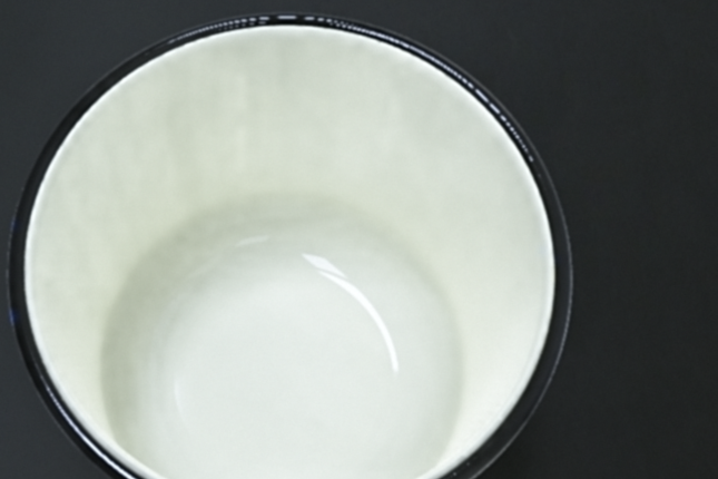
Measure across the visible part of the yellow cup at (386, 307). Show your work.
Physical size ≈ 8.8 cm
Edge pixels: (108, 476), (559, 204)
Size in the image = sqrt((559 - 108)^2 + (476 - 204)^2) = 527 px
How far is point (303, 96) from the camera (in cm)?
21.6
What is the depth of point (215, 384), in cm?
25.5
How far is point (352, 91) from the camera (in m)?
0.211
